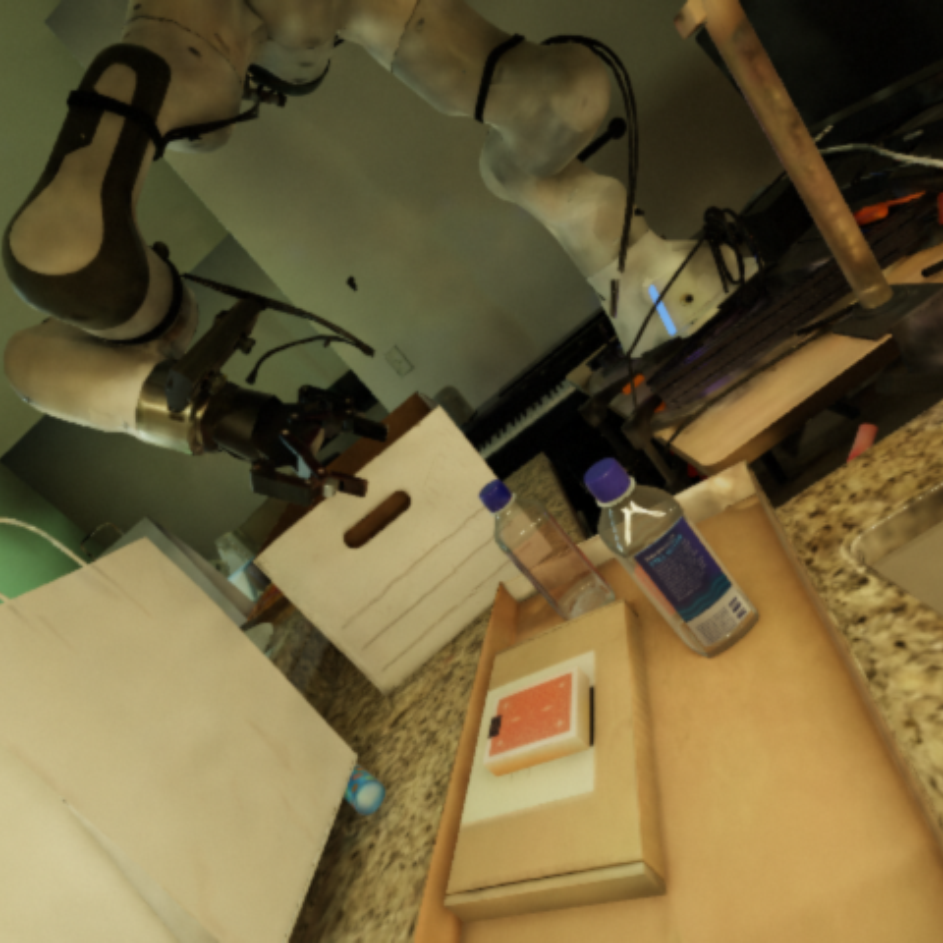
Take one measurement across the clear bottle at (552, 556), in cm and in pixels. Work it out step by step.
Actual size ≈ 5.9 cm
Opposite edges: (526, 578), (572, 540)
Apparent size = √((572 − 526)² + (578 − 540)²) = 60 px
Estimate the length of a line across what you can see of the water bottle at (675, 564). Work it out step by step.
Actual size ≈ 6.3 cm
Opposite edges: (642, 592), (706, 540)
Apparent size = √((706 − 642)² + (592 − 540)²) = 82 px
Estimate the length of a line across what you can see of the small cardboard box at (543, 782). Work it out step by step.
Actual size ≈ 22.7 cm
Opposite edges: (529, 638), (556, 909)
Apparent size = √((556 − 529)² + (909 − 638)²) = 272 px
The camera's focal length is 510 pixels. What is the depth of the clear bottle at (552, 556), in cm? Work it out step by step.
Distance from the camera = focal length × actual size / apparent size = 510 × 5.9 / 60 = 50.1 cm
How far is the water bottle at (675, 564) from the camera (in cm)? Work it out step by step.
Distance from the camera = focal length × actual size / apparent size = 510 × 6.3 / 82 = 39.2 cm
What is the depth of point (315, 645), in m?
0.869
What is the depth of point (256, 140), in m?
1.922
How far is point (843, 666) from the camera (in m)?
0.340
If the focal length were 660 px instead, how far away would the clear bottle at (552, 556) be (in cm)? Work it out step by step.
Distance from the camera = focal length × actual size / apparent size = 660 × 5.9 / 60 = 64.9 cm
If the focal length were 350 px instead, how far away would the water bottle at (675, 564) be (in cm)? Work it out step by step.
Distance from the camera = focal length × actual size / apparent size = 350 × 6.3 / 82 = 26.9 cm
